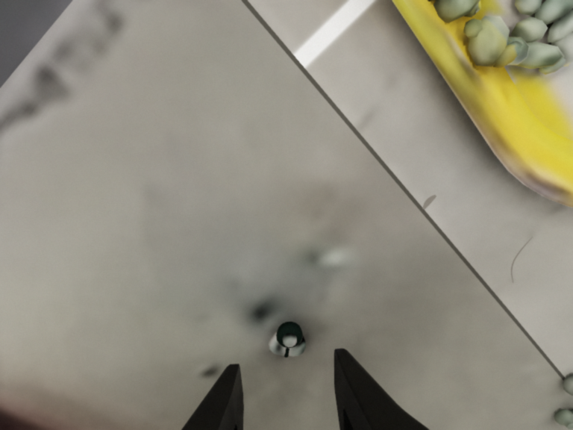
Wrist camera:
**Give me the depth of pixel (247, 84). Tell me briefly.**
In camera coordinates, pixel (247, 84) has a depth of 3.6 in.

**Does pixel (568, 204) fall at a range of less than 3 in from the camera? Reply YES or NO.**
NO

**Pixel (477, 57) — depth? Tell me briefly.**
By my estimate, pixel (477, 57) is 3.2 in from the camera.

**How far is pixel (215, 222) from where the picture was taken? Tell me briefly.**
The distance between the lens and pixel (215, 222) is 4.1 in.

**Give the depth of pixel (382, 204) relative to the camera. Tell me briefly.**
Measured from the camera, pixel (382, 204) is 4.1 in away.

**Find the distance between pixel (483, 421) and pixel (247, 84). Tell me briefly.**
From pixel (483, 421) to pixel (247, 84) it is 5.2 in.

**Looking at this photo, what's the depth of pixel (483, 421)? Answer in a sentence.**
From where the picture was taken, pixel (483, 421) is about 5.3 in away.

